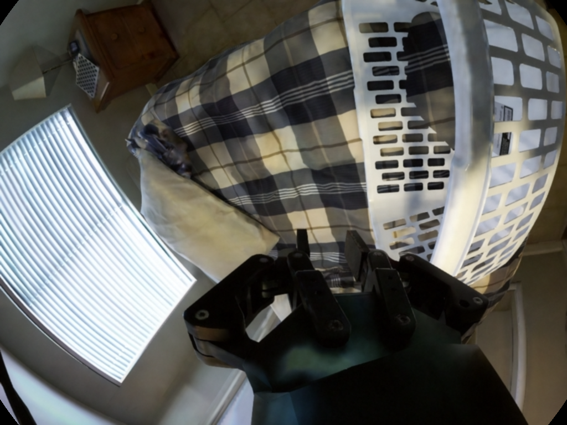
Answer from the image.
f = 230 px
Should the TCP slide left or right to align with the white laundry basket at (507, 117)? -> right
Which side would I find the point at (505, 166) on relative to my fingers, left or right? -> right
For the fingertips, which is closer: the point at (481, 217) or the point at (500, 241)? -> point at (481, 217)
How far must you still advance to be level with the white laundry basket at (507, 117) (cm)? Number only. -> 14.6
Which way, up or down in the wrist camera picture, should the jaws move so they point straight at the white laundry basket at (507, 117)? -> up
